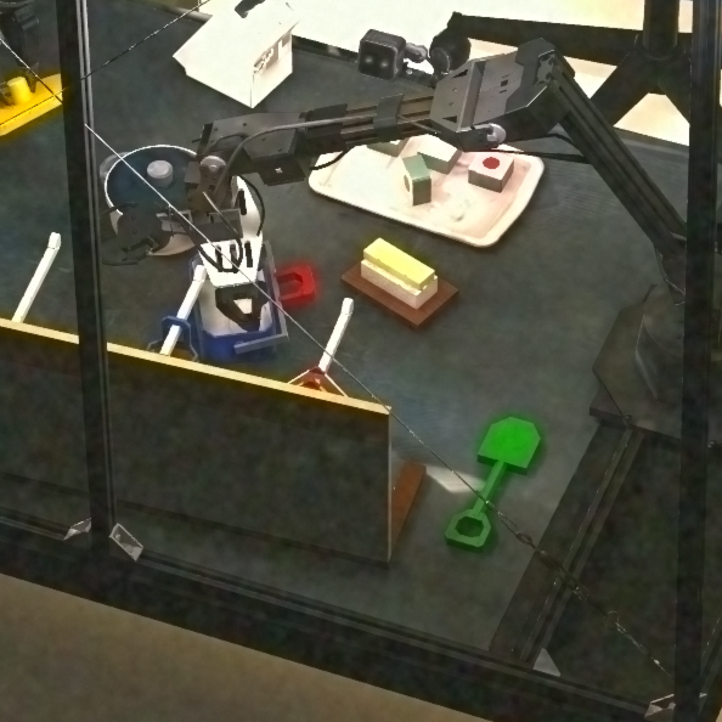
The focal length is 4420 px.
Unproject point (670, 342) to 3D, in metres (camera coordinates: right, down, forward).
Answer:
(0.305, -0.019, 4.364)

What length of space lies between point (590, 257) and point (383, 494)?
1.594ft

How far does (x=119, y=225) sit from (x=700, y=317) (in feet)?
2.78

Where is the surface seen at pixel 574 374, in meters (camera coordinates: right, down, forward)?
(0.216, 0.014, 4.471)

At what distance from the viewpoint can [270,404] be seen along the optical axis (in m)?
4.17

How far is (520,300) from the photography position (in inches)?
178.76

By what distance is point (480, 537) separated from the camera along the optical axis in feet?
14.14

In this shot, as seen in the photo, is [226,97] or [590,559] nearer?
[590,559]

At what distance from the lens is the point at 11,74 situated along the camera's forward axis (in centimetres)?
477.0

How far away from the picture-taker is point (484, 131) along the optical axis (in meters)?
4.18

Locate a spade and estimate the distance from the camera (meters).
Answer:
[511, 446], 4.389 meters

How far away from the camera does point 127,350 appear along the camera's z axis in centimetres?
418.7

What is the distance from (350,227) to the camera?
15.132 ft

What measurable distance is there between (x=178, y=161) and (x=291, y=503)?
1.595 ft

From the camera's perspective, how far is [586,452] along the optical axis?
14.439ft

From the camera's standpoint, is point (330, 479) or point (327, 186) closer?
point (330, 479)

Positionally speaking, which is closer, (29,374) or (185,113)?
(29,374)

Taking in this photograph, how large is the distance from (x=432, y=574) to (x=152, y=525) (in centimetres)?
28.0

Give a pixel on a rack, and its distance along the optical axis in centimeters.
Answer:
(163, 404), 421.9 centimeters
